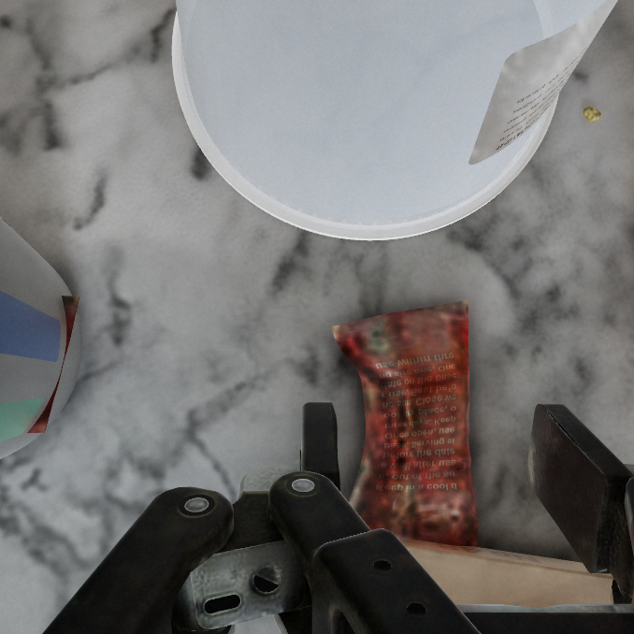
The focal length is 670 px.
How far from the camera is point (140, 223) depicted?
19.2 cm

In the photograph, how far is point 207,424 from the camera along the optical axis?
18.5 centimetres

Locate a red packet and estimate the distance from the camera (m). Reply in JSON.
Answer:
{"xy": [404, 374], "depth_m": 0.179}

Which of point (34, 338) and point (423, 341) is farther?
point (423, 341)

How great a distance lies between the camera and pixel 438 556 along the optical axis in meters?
0.168

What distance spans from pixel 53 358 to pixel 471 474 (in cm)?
11.4

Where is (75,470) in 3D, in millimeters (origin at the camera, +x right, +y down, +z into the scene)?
(-66, 42, 182)

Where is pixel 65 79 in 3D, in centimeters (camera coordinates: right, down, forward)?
(-7.5, -7.1, 19.7)

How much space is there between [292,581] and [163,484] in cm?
7.6

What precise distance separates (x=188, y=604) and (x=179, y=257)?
0.342 ft

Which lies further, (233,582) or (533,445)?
(533,445)

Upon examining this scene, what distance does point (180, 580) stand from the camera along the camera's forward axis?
3.86 inches

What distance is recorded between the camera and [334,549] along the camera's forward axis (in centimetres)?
9.4

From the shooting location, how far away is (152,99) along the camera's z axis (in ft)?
0.645

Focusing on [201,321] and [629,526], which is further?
[201,321]

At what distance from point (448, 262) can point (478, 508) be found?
0.069 meters

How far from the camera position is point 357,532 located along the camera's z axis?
0.342 ft

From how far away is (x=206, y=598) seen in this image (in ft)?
0.363
